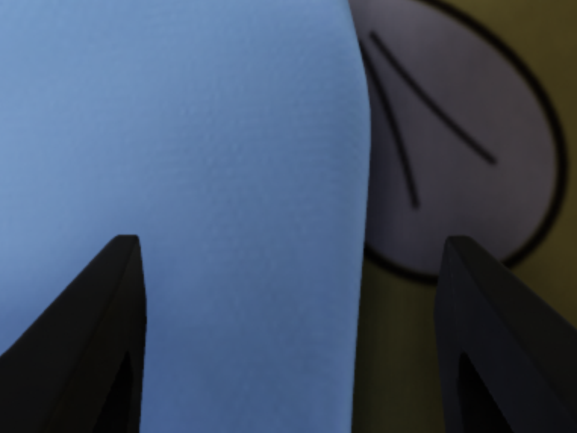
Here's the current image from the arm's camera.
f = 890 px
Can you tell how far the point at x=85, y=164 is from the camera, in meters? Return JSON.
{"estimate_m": 0.126}
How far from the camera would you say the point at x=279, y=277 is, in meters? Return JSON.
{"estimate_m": 0.120}
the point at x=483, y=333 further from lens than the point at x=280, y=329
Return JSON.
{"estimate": false}
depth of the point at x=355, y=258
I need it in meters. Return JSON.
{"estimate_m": 0.123}
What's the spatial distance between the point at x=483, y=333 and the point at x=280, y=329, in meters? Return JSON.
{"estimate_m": 0.032}
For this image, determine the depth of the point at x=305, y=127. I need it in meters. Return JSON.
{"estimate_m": 0.124}
